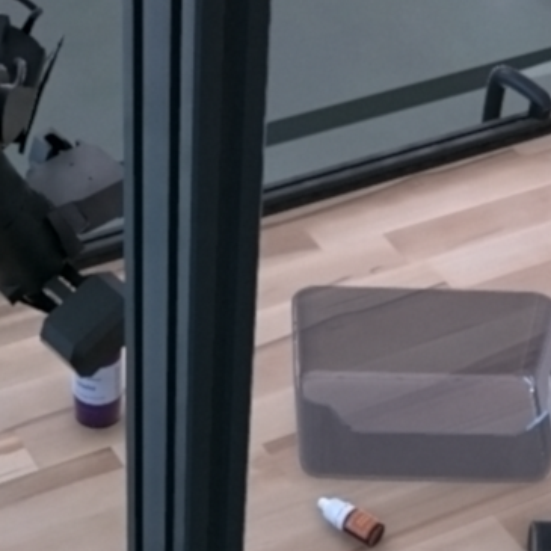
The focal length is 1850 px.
Which is nearer to the camera, would you say: the grey clear plastic bin seen at (418, 360) or point (200, 260)? Tell me briefly. Looks like point (200, 260).
What is the distance between the camera and point (121, 489)? A rough figure will do. Tell me briefly. I'd say 1.3 m.
which is deeper point (545, 221) or point (406, 541)
Tell me briefly. Point (545, 221) is further away.
What's the distance to point (331, 503) from the camera position? A rough figure will do. Tell me briefly. The depth is 1.3 m.
Report the depth value at point (267, 412). A rough figure will do. Tell me briefly. 1.4 m, roughly.
If you stretched a string from point (200, 260) straight to the grey clear plastic bin seen at (418, 360), how long would it be? A rough figure will do. Tell me briefly. The distance is about 0.9 m.
Point (275, 450) — depth? A rough figure will do. Tell me briefly. It's roughly 1.3 m from the lens.
